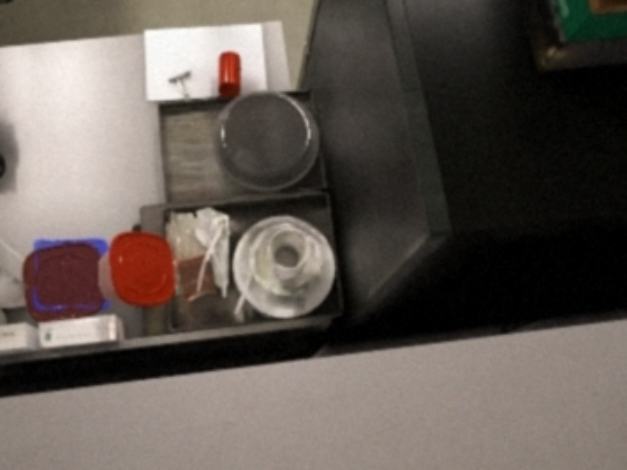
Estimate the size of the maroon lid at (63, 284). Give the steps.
True span ≈ 16.6 cm
Edges: (60, 244), (67, 320)
Span in pixels = sqrt((67 - 60)^2 + (320 - 244)^2) = 76 px
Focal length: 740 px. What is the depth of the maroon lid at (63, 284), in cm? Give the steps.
Depth = focal length * true span / span in pixels = 740 * 16.6 / 76 = 161.6 cm
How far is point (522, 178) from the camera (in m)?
1.006
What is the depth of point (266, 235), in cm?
162.4
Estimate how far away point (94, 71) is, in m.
1.868
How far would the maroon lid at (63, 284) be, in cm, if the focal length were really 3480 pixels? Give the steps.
Depth = focal length * true span / span in pixels = 3480 * 16.6 / 76 = 760.1 cm
